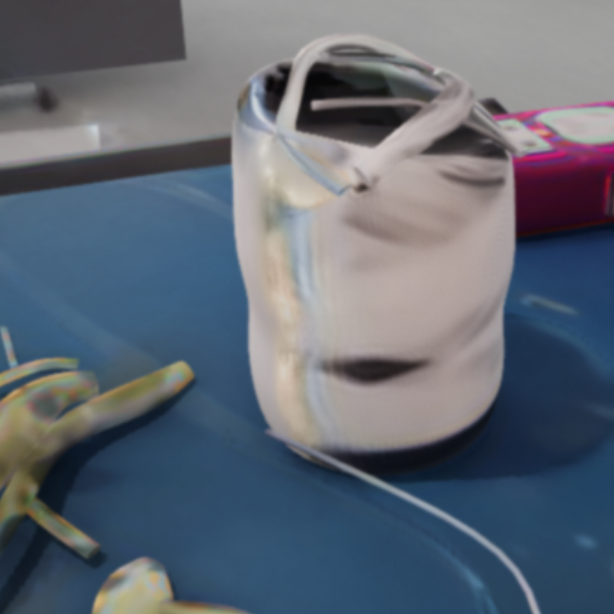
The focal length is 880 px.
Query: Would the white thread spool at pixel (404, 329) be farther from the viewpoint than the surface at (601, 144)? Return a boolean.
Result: False
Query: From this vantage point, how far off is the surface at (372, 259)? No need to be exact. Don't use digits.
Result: Twenty centimetres.
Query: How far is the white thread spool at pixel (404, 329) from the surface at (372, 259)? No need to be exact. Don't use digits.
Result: Two centimetres.
